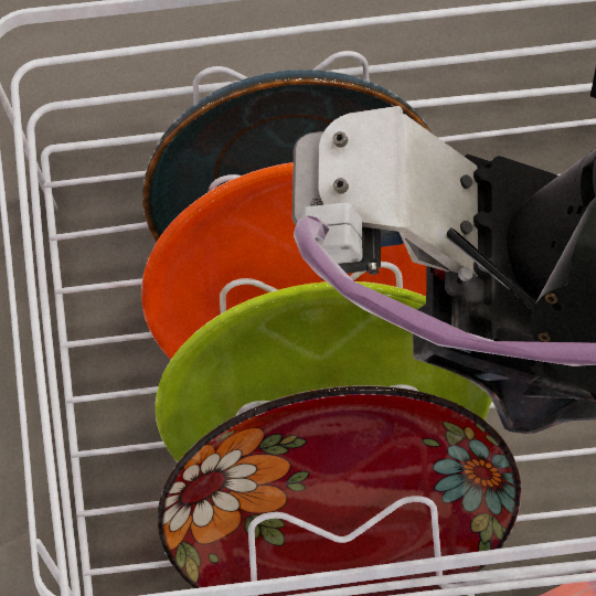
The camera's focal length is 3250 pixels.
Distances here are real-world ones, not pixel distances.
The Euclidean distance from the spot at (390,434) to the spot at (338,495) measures 0.04 m.
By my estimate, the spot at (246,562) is 1.45 m from the camera.
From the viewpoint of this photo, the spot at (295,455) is 1.40 m away.
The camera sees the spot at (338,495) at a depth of 1.43 m.
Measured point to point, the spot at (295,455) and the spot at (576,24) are 0.34 m apart.
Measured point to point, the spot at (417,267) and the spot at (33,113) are 0.21 m apart.
